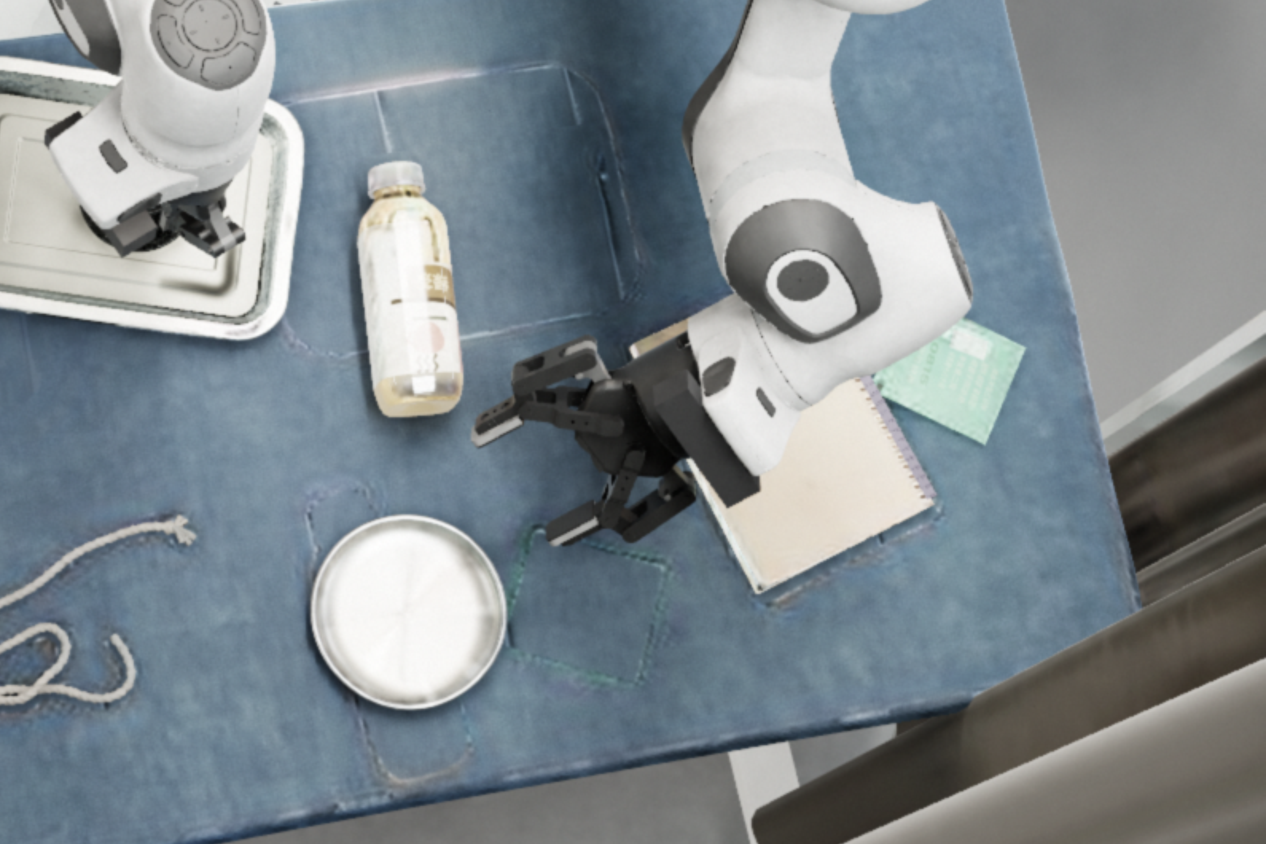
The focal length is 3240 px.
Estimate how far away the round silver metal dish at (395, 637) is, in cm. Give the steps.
Actual size ≈ 13.7 cm
Edges: (364, 523), (452, 698)
Apparent size = √((452 - 364)² + (698 - 523)²) = 196 px
Distance = focal length × actual size / apparent size = 3240 × 13.7 / 196 = 226.5 cm
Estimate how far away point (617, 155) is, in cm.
237.4
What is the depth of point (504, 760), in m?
2.253
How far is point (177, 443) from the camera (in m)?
2.266
